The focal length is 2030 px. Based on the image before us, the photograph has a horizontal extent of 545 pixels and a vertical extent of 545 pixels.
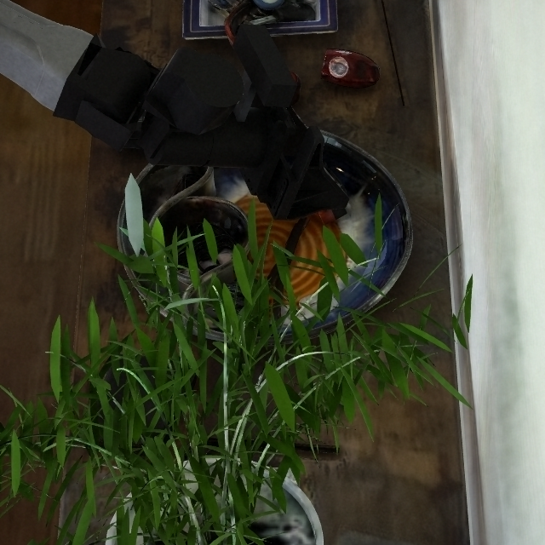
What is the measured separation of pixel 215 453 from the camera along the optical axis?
1.814 meters

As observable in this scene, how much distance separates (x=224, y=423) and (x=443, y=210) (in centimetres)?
63.4

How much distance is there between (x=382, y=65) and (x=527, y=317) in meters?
0.856

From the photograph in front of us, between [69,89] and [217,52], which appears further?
[217,52]

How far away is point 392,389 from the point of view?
1872mm

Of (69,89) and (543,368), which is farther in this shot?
(69,89)

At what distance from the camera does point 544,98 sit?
3.938 feet

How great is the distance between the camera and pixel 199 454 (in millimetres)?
1528

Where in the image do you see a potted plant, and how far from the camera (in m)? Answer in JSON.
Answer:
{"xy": [226, 484], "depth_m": 1.506}

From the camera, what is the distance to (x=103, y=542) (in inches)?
69.79

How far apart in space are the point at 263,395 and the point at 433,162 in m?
0.687

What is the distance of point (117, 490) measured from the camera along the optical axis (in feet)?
4.771

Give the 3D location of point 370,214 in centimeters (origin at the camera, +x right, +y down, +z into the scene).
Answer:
(9.6, -5.7, 199.0)

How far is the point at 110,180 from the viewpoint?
6.770 ft

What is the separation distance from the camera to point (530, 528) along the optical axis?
136.7 cm

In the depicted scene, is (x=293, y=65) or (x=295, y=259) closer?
(x=295, y=259)

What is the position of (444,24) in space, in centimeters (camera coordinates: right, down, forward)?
(18.0, -25.9, 211.7)

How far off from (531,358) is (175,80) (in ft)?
1.917
